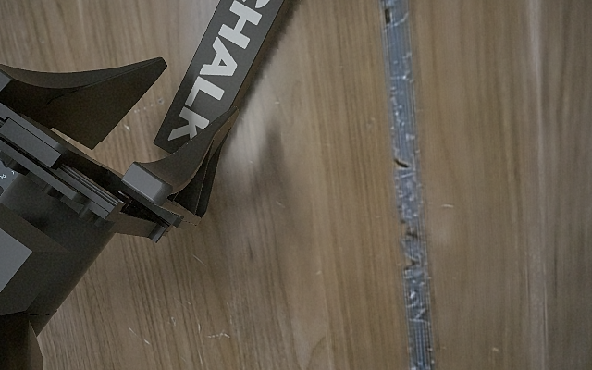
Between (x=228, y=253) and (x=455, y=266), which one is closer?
(x=455, y=266)

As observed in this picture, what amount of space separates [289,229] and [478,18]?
217 mm

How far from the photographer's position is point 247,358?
382 millimetres

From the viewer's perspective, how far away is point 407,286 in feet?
1.16

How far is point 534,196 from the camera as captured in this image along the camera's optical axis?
32.8 cm

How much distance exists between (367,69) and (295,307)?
207 mm

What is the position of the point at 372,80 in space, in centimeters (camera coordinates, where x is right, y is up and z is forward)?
(5.9, 8.1, 32.9)

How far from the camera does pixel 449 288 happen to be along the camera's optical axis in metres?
0.35

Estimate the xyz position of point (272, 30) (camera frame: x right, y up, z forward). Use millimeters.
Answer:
(-18, 116, 318)

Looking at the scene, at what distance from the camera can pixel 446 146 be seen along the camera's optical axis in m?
0.33

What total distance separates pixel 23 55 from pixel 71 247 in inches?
9.39

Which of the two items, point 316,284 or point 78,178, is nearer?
point 78,178

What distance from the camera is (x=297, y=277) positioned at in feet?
1.19

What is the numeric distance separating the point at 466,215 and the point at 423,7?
0.16 meters

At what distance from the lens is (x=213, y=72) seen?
1.053 ft

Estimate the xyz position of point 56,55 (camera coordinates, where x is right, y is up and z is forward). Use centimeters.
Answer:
(-20.1, 10.9, 35.7)

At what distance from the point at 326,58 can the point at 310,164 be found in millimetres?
84

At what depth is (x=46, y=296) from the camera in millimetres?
211

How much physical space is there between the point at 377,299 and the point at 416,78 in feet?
0.60

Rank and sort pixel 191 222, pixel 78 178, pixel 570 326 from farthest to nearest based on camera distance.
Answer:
pixel 570 326 > pixel 191 222 > pixel 78 178

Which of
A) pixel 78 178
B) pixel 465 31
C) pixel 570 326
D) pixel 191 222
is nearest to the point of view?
pixel 78 178

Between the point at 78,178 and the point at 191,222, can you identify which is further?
the point at 191,222

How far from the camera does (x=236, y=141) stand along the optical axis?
0.35 meters
